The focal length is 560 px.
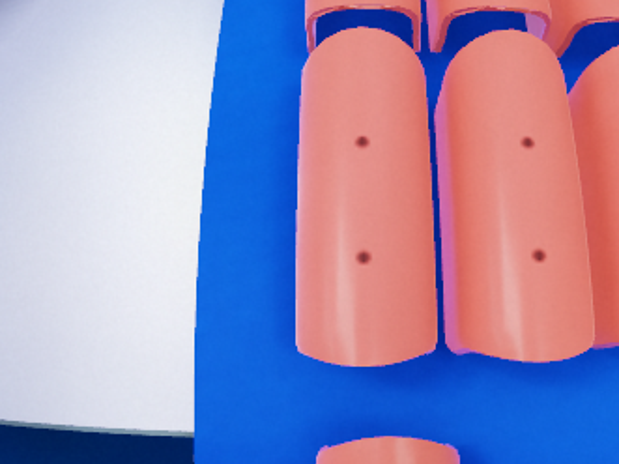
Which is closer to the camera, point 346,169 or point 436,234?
point 346,169

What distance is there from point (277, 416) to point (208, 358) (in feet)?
0.076

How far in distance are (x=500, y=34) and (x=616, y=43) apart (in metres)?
0.062

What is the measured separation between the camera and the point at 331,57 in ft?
0.415

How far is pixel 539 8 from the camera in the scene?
0.415ft

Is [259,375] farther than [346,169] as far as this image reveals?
Yes

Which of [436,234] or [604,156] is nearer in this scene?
[604,156]

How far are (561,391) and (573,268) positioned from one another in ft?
0.131

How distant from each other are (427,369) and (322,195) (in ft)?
0.168

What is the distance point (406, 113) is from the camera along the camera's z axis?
122mm

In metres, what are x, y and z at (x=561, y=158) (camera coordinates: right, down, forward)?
(0.054, -0.017, 0.114)

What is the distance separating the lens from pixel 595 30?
6.12 inches

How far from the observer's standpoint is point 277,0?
17.1 cm

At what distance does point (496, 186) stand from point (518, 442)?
0.064 m

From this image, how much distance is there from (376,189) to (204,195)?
58mm

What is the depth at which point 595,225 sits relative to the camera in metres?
0.122

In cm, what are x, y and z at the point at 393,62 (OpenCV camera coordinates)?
(1.9, -3.9, 12.5)

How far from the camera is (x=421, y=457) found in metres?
0.100

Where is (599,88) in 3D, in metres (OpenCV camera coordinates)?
(0.069, -0.037, 0.122)

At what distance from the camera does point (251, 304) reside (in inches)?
5.66

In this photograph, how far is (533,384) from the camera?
129 millimetres
